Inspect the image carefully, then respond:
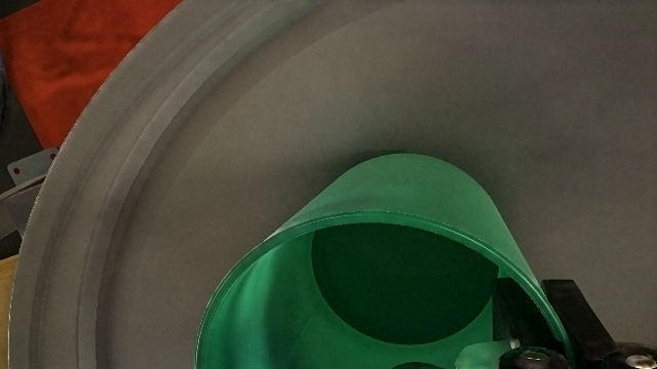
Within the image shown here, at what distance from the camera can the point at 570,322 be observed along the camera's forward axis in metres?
0.141

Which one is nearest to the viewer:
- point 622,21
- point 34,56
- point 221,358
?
point 221,358

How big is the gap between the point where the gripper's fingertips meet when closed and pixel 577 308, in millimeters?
20

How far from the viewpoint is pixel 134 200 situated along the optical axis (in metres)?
0.235

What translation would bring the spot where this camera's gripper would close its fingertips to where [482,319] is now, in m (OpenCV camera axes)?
(-0.003, 0.008, 0.041)

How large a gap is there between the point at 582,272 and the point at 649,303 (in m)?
0.022

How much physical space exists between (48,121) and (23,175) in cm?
9.9

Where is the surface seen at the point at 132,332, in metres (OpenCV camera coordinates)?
(-0.067, 0.051, 0.250)

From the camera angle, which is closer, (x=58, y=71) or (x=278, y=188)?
(x=278, y=188)

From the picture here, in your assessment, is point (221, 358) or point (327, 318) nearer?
point (221, 358)

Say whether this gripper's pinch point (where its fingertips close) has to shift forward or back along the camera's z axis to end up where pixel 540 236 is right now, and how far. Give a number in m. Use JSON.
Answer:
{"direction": "forward", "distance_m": 0.050}

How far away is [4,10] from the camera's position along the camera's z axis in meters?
1.031

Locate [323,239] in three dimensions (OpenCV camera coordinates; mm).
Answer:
(-1, 16, 211)

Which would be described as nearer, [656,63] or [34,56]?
[656,63]

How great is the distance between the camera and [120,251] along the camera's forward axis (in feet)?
0.793

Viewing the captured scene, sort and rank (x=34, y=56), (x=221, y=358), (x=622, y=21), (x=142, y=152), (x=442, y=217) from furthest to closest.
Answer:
1. (x=34, y=56)
2. (x=142, y=152)
3. (x=622, y=21)
4. (x=221, y=358)
5. (x=442, y=217)

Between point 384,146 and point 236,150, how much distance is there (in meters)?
0.046

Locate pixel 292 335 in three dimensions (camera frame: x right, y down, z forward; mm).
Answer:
(-10, 41, 194)

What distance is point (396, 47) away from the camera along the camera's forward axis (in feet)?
0.682

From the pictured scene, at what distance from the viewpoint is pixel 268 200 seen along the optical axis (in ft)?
0.747

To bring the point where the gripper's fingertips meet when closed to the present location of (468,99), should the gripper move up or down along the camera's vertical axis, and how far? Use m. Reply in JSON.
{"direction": "up", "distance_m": 0.055}

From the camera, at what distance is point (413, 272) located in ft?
0.688

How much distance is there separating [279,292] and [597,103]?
103 mm

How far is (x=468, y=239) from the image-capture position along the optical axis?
0.130 m

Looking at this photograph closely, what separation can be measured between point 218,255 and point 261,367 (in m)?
0.067

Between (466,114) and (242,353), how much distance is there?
0.094m

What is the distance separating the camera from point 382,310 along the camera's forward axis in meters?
0.215
